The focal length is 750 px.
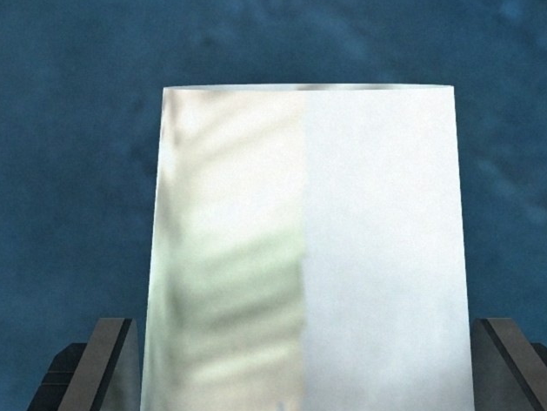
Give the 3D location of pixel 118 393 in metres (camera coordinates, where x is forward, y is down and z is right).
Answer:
(0.132, 0.033, -0.027)

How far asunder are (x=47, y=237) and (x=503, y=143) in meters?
0.124

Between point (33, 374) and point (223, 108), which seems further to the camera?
point (33, 374)

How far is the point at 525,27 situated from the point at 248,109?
0.345ft

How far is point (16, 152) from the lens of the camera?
0.636 ft

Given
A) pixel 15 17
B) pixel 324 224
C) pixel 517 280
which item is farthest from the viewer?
pixel 517 280

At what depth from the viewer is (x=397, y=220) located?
0.114m

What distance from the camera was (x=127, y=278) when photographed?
20.6 cm

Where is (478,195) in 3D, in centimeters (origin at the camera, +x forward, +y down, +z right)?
(20.1, -0.3, 5.5)

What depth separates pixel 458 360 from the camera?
0.414 feet

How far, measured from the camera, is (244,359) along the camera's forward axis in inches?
4.52

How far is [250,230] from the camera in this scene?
113mm

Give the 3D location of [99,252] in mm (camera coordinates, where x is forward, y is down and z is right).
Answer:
(203, 13, -47)

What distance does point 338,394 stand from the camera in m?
0.114

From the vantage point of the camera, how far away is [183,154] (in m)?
0.120

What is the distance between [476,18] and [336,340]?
107 mm

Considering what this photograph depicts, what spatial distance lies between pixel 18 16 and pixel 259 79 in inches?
2.42

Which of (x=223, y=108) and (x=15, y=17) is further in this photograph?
(x=15, y=17)

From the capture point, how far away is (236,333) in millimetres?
115

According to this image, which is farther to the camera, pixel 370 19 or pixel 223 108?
pixel 370 19

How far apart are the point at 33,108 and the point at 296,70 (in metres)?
0.068

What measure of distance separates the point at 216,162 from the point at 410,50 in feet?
0.299

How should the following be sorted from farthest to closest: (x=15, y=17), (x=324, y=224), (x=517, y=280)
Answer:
(x=517, y=280), (x=15, y=17), (x=324, y=224)
